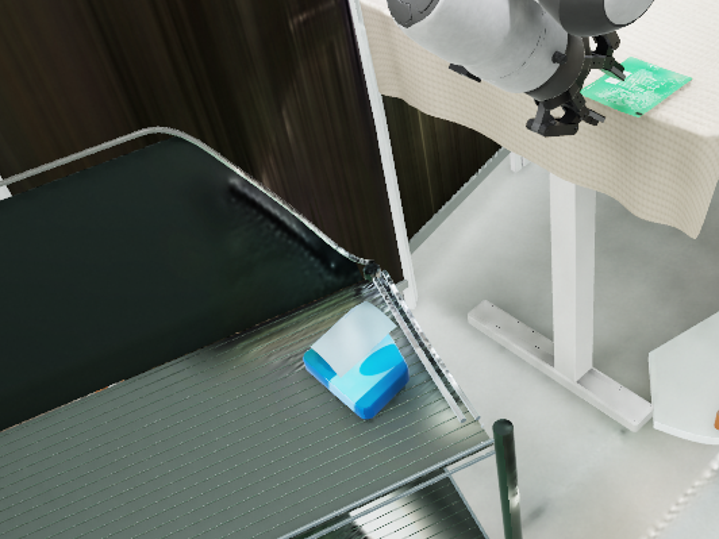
(1) distance camera the trolley at x=345, y=512
[a] 98.9cm
[b] 64.8cm
Solution: a
(2) I'd like to know which is nearer the camera: the surface at x=216, y=500 or the surface at x=200, y=332.
[a] the surface at x=200, y=332
[b] the surface at x=216, y=500
Solution: b
(3) Compute the depth of the surface at x=76, y=83 in camera coordinates.
[a] 79.3cm
[b] 174.9cm
[c] 117.7cm
Solution: c
(4) What's the camera depth reading for the green packet at x=635, y=100?
[a] 58.0cm
[b] 161.0cm
[c] 96.6cm
Solution: c
(5) From this vantage point, how far off is the surface at x=369, y=459?
[a] 40.3cm
[b] 25.1cm
[c] 103.5cm
[d] 64.6cm
Solution: c
(6) the depth at the surface at x=295, y=414?
[a] 158.2cm
[b] 226.6cm
[c] 324.6cm
[d] 110.5cm
Solution: d
(7) Compute the depth of the surface at x=47, y=469 in camera coordinates.
[a] 111.0cm
[b] 157.4cm
Solution: a
(8) What is the depth value of the surface at x=231, y=100?
[a] 597.1cm
[b] 281.5cm
[c] 132.7cm
[d] 1266.4cm
Solution: c
